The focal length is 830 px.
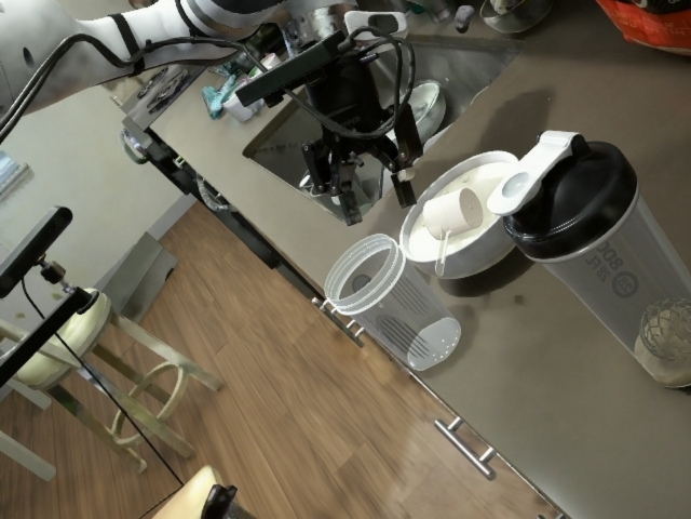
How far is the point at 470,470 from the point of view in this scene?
2076mm

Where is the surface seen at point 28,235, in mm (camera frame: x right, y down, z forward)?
(-492, -38, 1283)

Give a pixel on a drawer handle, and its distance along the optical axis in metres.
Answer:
[473, 454], 0.919 metres

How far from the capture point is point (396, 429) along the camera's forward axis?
2.377 meters

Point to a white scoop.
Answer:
[441,220]

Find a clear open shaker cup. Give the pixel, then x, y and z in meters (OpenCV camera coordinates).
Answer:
(394, 318), at (0.049, 0.059, 0.828)

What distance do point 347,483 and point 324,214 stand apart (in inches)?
49.53

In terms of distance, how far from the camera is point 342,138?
894 mm

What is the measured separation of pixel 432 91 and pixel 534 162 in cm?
123.2

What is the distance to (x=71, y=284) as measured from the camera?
1.309 m

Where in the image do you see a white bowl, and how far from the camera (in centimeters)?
(476, 249), 85.7 centimeters

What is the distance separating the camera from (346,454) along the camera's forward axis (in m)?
2.456

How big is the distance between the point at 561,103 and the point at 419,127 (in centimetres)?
61.8

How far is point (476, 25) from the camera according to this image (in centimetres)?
143.5

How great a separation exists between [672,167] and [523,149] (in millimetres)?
245

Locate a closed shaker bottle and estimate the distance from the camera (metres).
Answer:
(658,311), 0.595 metres

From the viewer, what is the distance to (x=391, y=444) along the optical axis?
92.43 inches

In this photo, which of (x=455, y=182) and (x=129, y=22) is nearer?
(x=129, y=22)

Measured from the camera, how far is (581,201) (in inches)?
21.49

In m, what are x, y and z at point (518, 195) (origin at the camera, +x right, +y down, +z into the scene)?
(0.116, -0.043, 0.554)

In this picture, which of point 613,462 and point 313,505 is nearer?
point 613,462

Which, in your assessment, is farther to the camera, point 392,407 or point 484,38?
point 392,407
